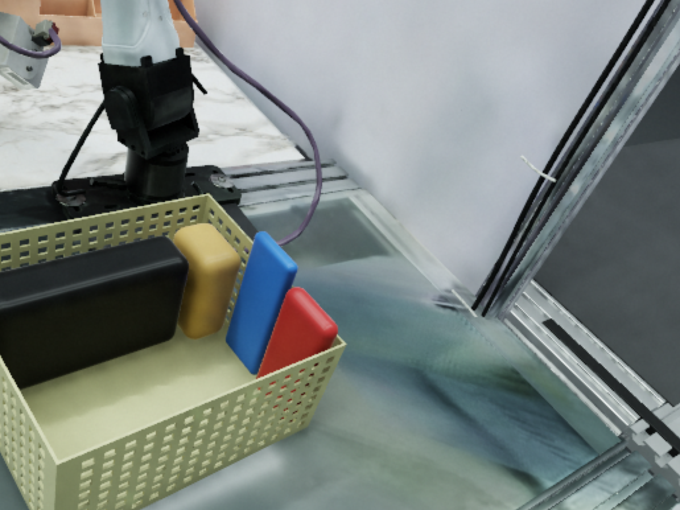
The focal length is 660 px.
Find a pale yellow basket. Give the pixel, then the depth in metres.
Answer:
[95, 468], 0.385 metres

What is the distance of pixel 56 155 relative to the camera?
0.758 meters

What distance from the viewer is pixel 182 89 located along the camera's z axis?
0.677 meters

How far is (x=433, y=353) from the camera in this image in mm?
697

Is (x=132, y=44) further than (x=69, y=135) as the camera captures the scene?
No

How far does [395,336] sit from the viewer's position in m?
0.699

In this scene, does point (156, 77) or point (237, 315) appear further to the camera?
point (156, 77)

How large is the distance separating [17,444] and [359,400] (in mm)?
303

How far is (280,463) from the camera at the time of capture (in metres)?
0.532

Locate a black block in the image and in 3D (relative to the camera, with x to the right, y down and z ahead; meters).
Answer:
(147, 290), at (-0.154, 0.028, 0.518)

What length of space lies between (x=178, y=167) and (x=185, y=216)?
0.119 m

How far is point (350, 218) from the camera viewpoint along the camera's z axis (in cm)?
84.6

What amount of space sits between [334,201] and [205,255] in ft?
1.119

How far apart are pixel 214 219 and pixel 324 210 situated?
0.259 m

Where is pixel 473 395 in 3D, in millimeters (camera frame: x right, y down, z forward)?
(134, 143, 667)

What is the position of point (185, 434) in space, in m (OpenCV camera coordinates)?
(-0.104, 0.120, 0.431)

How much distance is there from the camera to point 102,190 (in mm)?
707

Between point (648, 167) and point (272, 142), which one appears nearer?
point (272, 142)

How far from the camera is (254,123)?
0.961m
